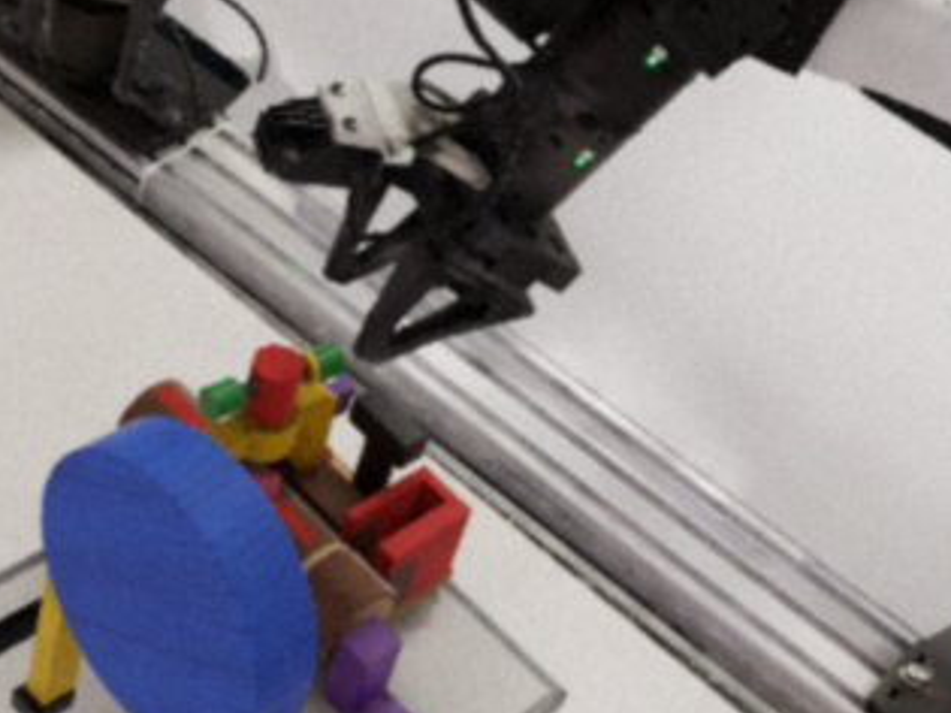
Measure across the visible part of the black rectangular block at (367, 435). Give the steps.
Physical size ≈ 4.0 cm
Endpoints: (347, 415), (399, 467)
Size in the image = √((399 - 347)² + (467 - 415)²) = 74 px
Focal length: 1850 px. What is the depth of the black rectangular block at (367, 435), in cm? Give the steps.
Distance from the camera = focal length · physical size / size in the image = 1850 · 4.0 / 74 = 100.0 cm
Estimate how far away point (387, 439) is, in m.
0.932
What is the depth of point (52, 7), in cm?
128.3
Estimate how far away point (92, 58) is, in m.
1.292
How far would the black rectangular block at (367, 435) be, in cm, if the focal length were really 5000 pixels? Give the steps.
Distance from the camera = focal length · physical size / size in the image = 5000 · 4.0 / 74 = 270.3 cm
